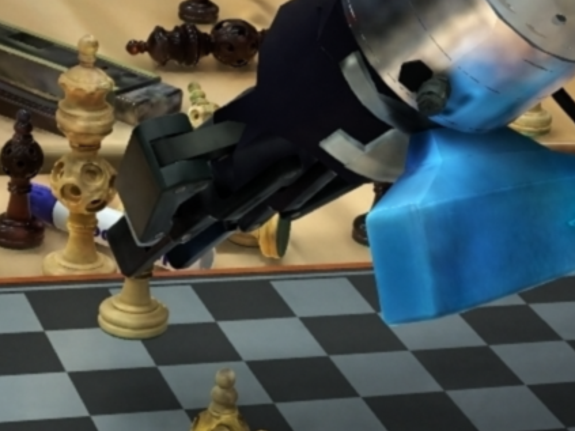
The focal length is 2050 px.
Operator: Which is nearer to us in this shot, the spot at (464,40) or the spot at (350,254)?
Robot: spot at (464,40)
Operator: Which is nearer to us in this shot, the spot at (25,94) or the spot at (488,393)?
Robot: spot at (488,393)
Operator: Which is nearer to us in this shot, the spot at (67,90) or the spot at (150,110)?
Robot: spot at (67,90)
